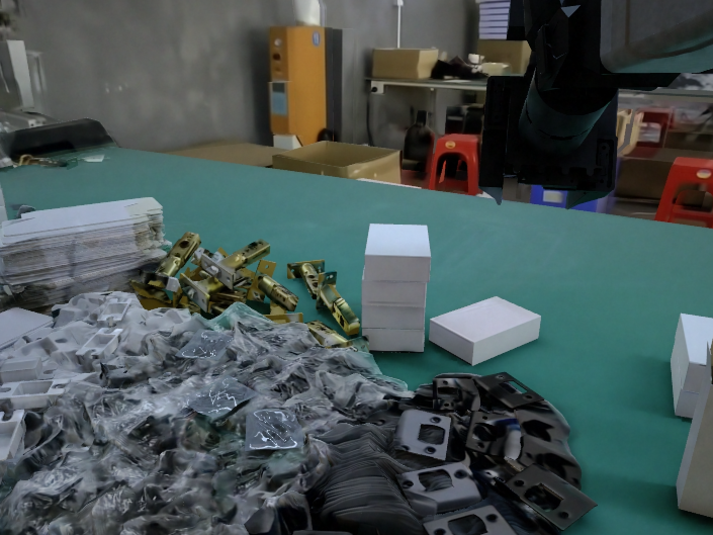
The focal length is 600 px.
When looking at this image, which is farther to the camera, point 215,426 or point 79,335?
point 79,335

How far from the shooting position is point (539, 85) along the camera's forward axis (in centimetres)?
39.6

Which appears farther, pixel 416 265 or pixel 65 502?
pixel 416 265

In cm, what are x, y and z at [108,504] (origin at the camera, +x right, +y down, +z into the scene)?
(-17.6, 16.8, 42.2)

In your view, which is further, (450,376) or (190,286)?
(190,286)

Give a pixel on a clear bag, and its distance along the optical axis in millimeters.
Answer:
(16,477), 469 millimeters

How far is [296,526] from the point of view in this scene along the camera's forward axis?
425 millimetres

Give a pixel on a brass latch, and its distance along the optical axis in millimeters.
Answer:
[171,265], 745 millimeters

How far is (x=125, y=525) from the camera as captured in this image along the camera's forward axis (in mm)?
408

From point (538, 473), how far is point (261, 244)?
1.513 ft

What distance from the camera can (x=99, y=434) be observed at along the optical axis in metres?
0.50

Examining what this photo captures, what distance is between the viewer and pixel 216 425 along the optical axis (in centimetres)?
50.7

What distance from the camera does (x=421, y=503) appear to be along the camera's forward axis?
1.450ft

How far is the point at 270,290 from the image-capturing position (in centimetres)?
76.8

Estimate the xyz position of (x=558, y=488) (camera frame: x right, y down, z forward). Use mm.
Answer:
(154, 169, 460)

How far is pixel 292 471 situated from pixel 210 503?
64 mm

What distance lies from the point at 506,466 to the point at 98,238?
551 mm

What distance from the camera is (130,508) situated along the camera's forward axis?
425mm

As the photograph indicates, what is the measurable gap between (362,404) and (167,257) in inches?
13.80
